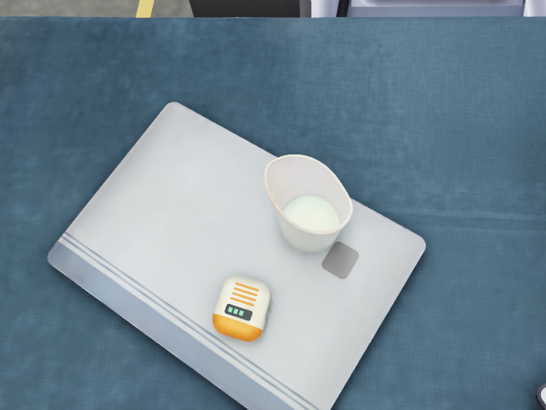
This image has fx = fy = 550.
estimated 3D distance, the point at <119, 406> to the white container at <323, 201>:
26.1cm
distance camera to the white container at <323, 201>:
52.2cm
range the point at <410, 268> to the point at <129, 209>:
27.3cm
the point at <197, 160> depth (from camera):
55.4cm
